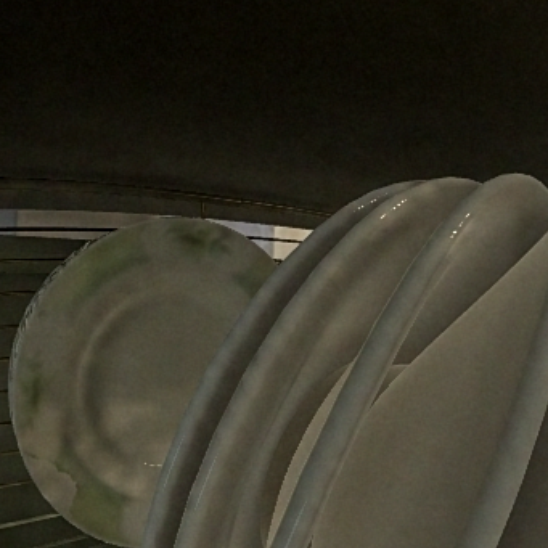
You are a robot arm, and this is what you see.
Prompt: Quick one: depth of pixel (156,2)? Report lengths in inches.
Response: 2.9

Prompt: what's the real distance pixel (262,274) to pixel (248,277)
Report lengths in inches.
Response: 0.4

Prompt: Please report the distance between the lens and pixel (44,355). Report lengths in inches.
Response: 7.3

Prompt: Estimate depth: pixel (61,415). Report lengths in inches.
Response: 7.5

